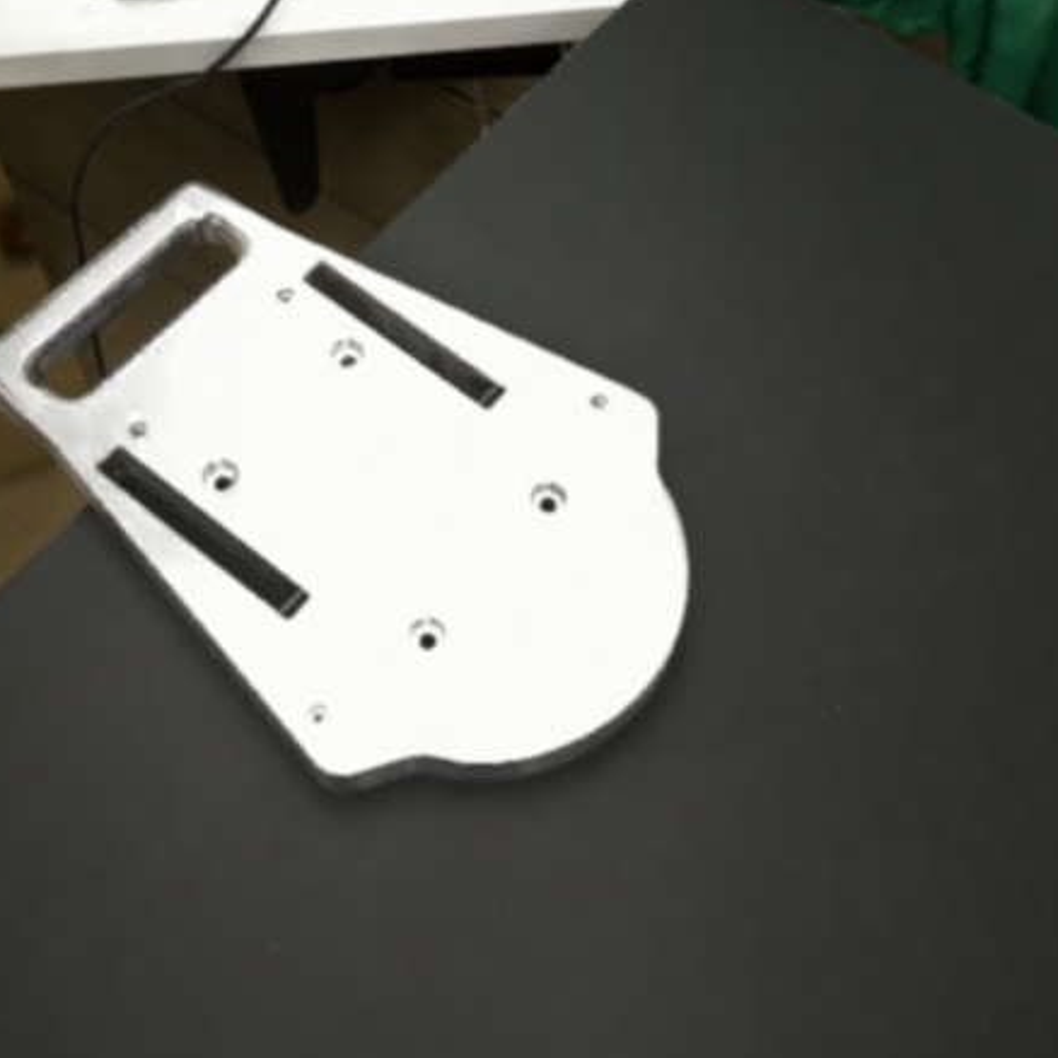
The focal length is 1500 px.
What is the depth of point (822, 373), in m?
0.62
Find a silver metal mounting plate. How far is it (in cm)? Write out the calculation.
Location: (515, 496)
Edges: (195, 631), (528, 342)
Apparent size = sqrt((528 - 195)^2 + (631 - 342)^2) = 441 px
Actual size: about 16.9 cm
Depth = focal length * actual size / apparent size = 1500 * 16.9 / 441 = 57.5 cm
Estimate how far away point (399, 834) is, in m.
0.51
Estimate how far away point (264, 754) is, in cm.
52.3
